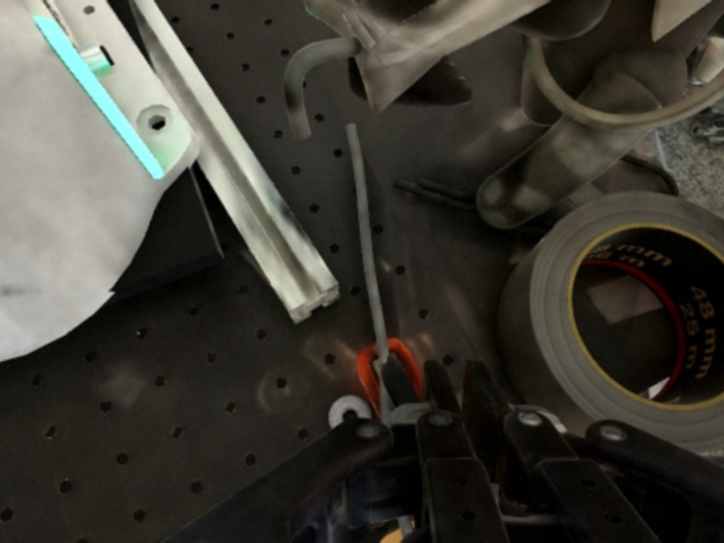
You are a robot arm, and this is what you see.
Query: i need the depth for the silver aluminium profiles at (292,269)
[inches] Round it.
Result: 9 inches
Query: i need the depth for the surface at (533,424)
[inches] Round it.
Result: 5 inches
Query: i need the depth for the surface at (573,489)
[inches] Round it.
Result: 3 inches
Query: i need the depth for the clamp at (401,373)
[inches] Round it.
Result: 8 inches
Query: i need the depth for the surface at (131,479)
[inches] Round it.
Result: 8 inches
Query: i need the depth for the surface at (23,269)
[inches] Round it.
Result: 7 inches
